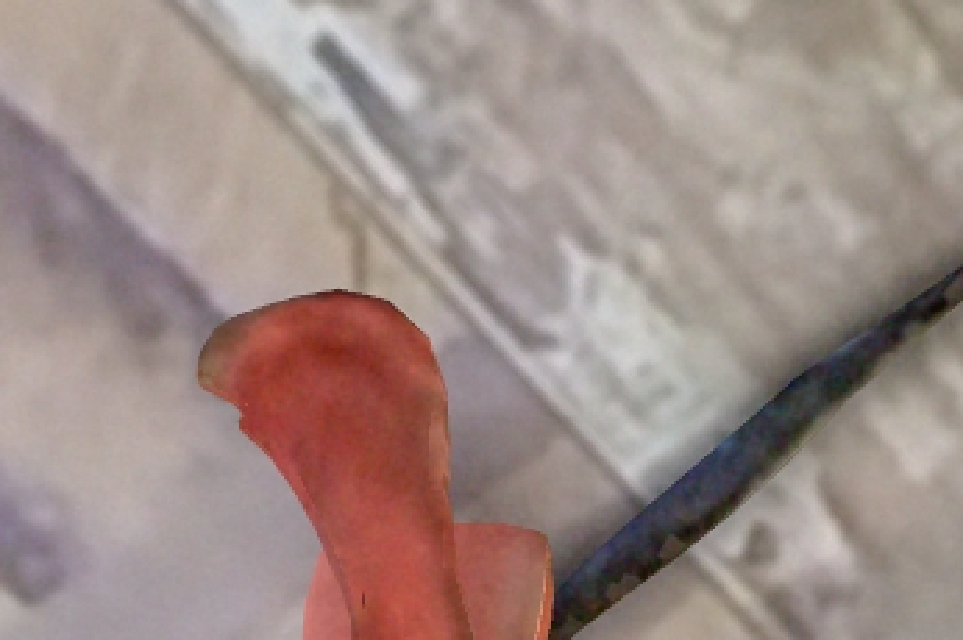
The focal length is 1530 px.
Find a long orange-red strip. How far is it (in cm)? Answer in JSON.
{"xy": [327, 374], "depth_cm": 21.0}
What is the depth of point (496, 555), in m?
0.338
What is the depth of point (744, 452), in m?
0.361
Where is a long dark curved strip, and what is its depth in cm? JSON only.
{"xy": [599, 585], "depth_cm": 38.6}
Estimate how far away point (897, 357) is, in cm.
35.0
